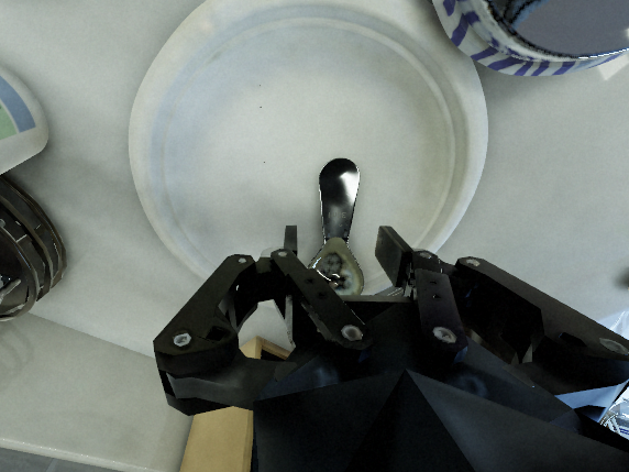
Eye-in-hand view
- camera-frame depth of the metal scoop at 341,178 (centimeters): 19
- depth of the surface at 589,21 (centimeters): 11
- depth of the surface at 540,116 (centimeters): 18
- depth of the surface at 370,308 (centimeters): 11
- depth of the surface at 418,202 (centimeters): 20
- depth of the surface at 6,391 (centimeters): 20
